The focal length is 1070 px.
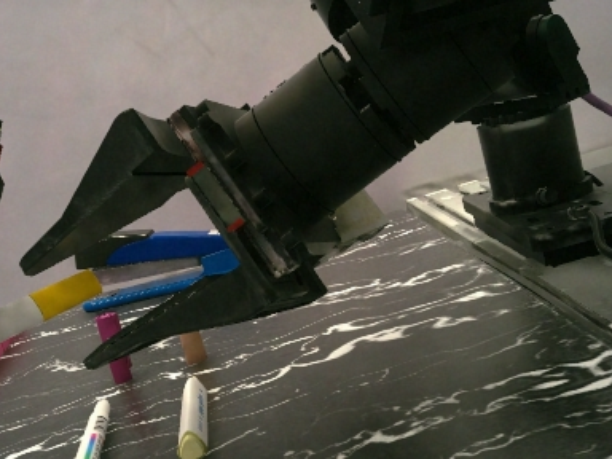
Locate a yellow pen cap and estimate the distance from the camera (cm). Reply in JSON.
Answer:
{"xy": [80, 290], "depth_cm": 43.4}

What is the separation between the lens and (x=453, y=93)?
425 mm

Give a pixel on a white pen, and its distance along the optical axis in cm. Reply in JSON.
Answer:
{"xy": [198, 392], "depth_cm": 53.0}

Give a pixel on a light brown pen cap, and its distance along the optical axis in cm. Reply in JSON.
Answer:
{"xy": [195, 353], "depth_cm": 62.0}

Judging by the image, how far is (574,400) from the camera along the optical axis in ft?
1.371

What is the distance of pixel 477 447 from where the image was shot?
1.310ft

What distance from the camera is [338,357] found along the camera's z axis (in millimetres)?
557

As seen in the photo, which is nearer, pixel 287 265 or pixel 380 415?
pixel 287 265

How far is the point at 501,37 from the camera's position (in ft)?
1.399

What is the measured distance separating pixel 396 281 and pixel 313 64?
0.273m

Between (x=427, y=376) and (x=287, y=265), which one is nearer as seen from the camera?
(x=287, y=265)

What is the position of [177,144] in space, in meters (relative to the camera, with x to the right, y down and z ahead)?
(-0.055, -0.036, 0.457)

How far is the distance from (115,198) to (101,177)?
11mm

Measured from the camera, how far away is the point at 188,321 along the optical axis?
0.418 m

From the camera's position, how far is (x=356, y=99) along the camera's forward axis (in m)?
0.434

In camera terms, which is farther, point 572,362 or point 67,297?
point 572,362

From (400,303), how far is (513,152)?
0.135 metres

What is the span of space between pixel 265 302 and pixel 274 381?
0.144 meters

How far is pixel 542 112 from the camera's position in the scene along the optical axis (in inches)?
27.28

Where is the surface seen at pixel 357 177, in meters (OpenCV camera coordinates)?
(0.021, -0.021, 0.440)
